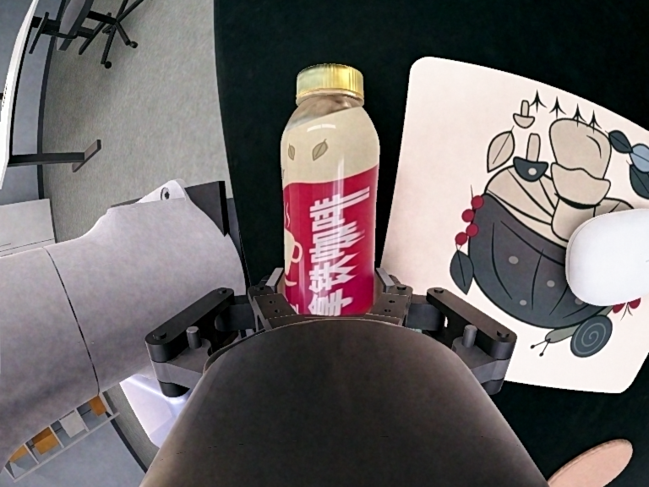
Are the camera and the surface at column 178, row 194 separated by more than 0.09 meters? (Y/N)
Y.
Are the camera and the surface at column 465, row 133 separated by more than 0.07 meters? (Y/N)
Y.
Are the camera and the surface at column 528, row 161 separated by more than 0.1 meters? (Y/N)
Y.
